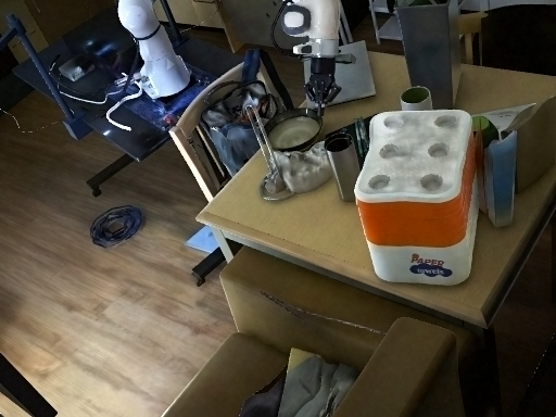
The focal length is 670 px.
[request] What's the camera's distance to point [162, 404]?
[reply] 2.49 m
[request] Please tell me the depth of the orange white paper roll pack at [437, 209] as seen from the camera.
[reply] 1.39 m
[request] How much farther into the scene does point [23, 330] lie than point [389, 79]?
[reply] 0.74 m
